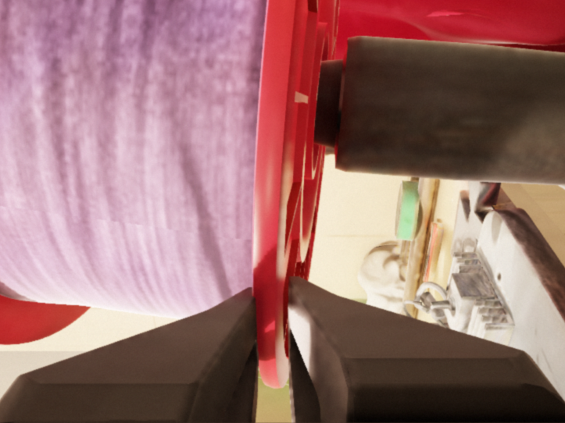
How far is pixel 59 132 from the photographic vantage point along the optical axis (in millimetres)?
110

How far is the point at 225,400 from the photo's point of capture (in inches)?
2.55

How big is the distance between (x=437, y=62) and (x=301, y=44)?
0.061 metres

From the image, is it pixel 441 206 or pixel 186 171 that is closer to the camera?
pixel 186 171

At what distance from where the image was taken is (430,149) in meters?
0.161

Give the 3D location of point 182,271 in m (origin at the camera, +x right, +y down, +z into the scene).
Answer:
(-0.025, 0.015, 0.124)

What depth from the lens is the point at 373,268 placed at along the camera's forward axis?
832mm

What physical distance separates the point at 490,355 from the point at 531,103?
12.9 centimetres

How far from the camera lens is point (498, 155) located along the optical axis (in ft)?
0.525

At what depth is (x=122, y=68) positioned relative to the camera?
0.104m

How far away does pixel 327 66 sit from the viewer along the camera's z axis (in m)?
0.170

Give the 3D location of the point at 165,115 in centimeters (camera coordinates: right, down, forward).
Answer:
(-2.5, -2.0, 10.5)

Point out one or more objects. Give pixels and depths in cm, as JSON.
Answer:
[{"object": "green tape roll", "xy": [403, 220], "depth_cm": 68.6}]

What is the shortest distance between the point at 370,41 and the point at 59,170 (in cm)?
10.6

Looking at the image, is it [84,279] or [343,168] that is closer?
[84,279]

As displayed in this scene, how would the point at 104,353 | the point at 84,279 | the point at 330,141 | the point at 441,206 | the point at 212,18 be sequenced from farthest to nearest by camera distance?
the point at 441,206 > the point at 330,141 > the point at 84,279 > the point at 212,18 > the point at 104,353

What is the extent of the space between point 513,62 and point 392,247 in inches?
27.89

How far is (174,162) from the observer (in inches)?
4.22
